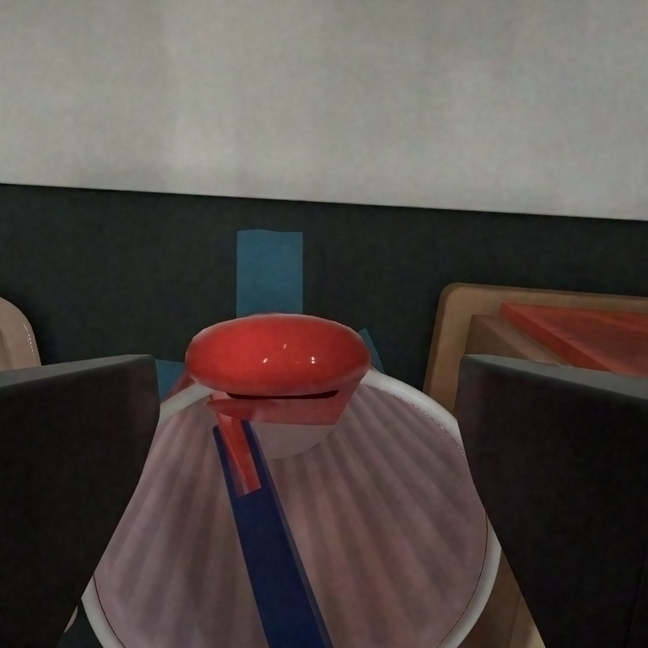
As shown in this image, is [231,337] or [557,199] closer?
[231,337]

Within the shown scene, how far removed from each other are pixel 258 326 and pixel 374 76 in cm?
17.9

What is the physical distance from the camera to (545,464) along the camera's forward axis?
70 mm

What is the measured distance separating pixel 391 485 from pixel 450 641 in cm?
5.7

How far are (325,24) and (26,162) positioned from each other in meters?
0.110

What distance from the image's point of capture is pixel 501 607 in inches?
8.38

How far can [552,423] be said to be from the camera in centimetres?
6.8

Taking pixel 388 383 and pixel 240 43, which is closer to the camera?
pixel 388 383

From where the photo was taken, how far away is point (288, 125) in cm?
23.2

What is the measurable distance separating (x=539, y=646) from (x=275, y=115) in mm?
180

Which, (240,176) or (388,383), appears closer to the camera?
(388,383)

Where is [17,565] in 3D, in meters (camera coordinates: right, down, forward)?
(-0.029, 0.023, 0.064)

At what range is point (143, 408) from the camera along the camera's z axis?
0.311ft

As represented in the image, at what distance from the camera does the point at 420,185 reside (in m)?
0.244

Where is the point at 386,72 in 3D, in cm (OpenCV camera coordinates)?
(2.2, -8.6, 23.1)

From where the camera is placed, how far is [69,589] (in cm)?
7.4

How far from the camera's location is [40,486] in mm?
67
